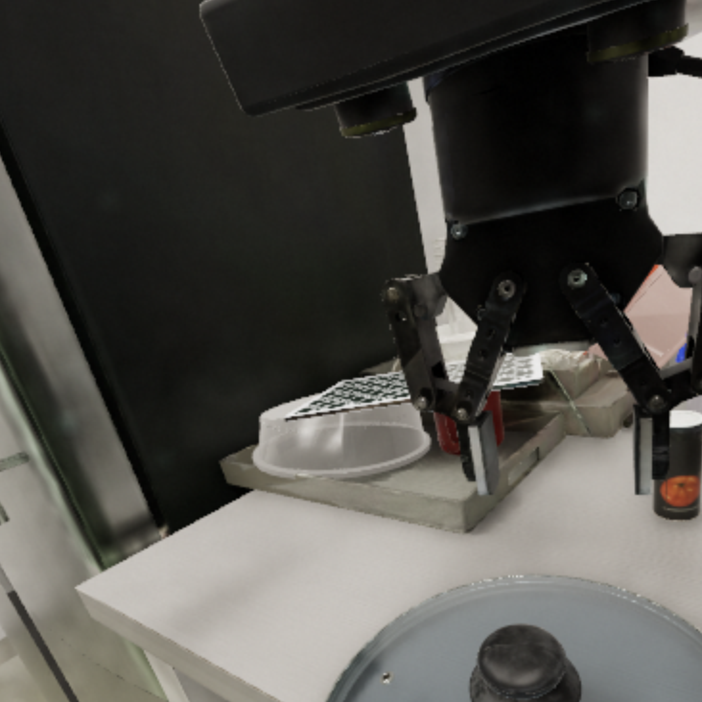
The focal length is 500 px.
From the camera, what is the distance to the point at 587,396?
2.033 feet

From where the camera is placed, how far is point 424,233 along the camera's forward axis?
3.565ft

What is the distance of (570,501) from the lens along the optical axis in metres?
0.444

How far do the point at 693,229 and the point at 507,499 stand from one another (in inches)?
22.11

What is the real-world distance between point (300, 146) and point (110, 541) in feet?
2.043

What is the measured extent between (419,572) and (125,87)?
2.065 feet

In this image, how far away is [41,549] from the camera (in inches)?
28.82

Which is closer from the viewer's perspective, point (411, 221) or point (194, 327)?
point (194, 327)

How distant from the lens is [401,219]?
1.036m

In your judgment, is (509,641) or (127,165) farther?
(127,165)

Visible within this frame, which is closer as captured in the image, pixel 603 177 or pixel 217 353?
pixel 603 177

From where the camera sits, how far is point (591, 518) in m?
0.405

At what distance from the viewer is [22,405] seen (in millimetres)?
600

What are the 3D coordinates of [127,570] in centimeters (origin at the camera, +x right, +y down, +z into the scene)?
(-22.3, 24.2, 53.2)

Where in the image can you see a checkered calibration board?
(351, 397)

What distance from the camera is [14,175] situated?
0.620 m

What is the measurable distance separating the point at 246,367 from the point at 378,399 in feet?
0.860

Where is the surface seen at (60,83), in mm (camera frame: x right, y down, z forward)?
(-275, -246, 654)
